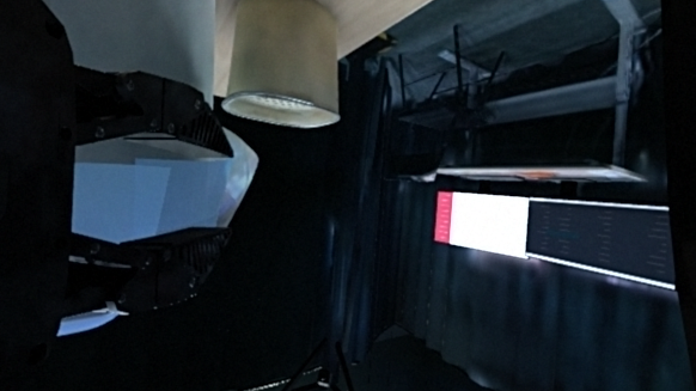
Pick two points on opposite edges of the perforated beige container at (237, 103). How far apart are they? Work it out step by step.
Actual size ≈ 14.7 cm
Edge pixels: (228, 100), (335, 121)
Size in the image = √((335 − 228)² + (121 − 100)²) = 109 px
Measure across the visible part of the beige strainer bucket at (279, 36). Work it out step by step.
Actual size ≈ 13.1 cm
Edge pixels: (232, 47), (337, 53)
Size in the image = √((337 − 232)² + (53 − 47)²) = 105 px
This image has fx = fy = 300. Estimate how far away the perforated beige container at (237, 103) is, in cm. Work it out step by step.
Depth = focal length × actual size / size in the image = 300 × 14.7 / 109 = 40.5 cm
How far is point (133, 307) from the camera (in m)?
0.109
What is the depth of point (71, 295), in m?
0.088
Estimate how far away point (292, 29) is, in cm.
34.4
